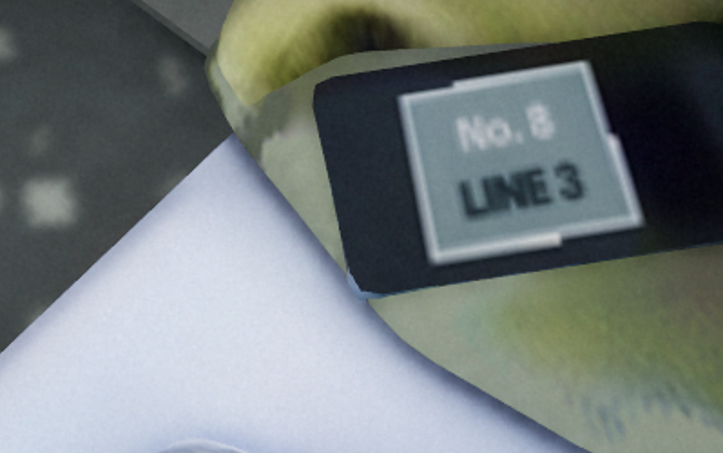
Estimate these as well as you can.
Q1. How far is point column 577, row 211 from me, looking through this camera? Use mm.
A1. Roughly 298 mm.

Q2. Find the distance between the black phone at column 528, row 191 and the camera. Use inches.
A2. Somewhere near 11.9 in.

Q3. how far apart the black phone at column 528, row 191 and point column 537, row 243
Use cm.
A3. Approximately 1.8 cm.

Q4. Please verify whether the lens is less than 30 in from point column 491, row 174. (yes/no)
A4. yes

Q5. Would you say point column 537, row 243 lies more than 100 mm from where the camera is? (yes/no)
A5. yes

